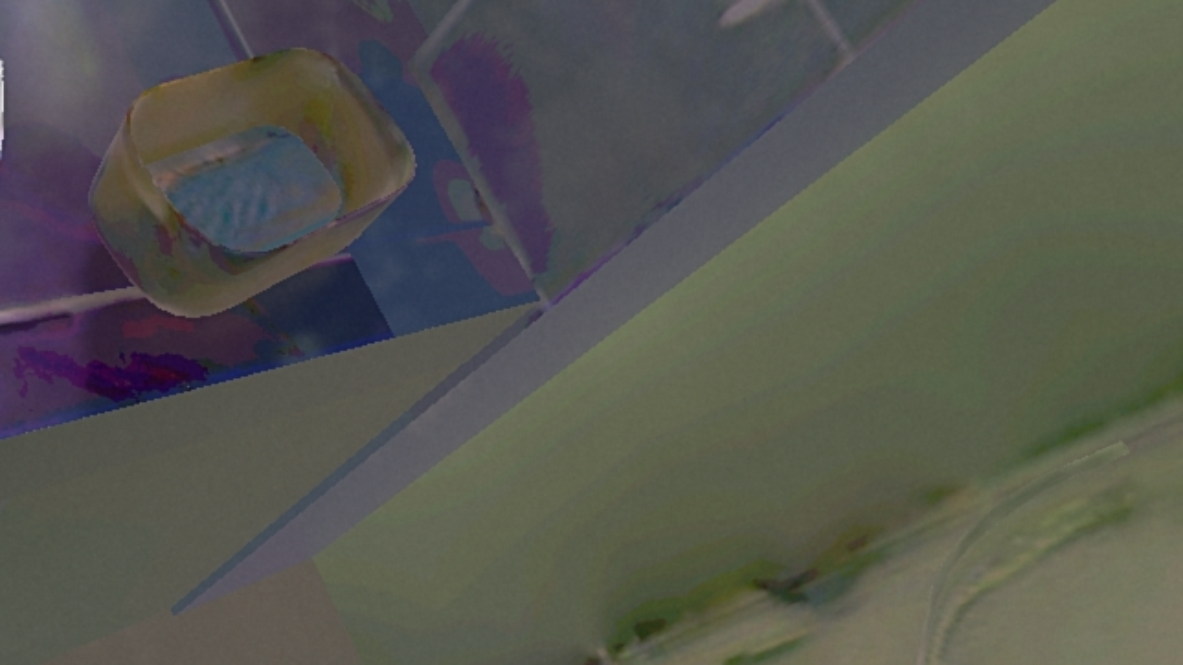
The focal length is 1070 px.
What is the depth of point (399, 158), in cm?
69.6
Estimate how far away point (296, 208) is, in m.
0.673
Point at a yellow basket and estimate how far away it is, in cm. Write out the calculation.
Pixel: (144, 254)
Opposite edges: (194, 75), (297, 273)
Span in the image = √((297 - 194)² + (273 - 75)²) = 223 px
Actual span ≈ 12.7 cm
Depth = focal length × actual span / span in the image = 1070 × 12.7 / 223 = 60.9 cm
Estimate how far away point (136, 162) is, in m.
0.555
